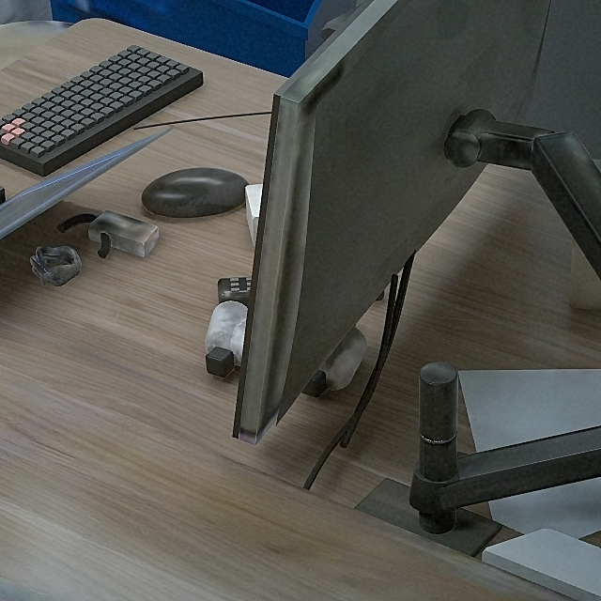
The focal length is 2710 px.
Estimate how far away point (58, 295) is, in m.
2.88
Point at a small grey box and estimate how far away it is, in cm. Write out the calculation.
Location: (135, 235)
Edges: (91, 222), (155, 243)
Size in pixels = √((155 − 91)² + (243 − 222)²) = 67 px
Physical size ≈ 7.6 cm
Distance from the camera = focal length × physical size ÷ size in pixels = 2710 × 7.6 ÷ 67 = 307.4 cm
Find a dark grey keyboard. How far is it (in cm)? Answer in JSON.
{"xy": [118, 102], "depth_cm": 317.0}
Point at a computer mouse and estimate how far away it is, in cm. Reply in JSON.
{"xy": [193, 194], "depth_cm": 298.6}
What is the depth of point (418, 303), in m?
2.83
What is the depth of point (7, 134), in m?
3.12
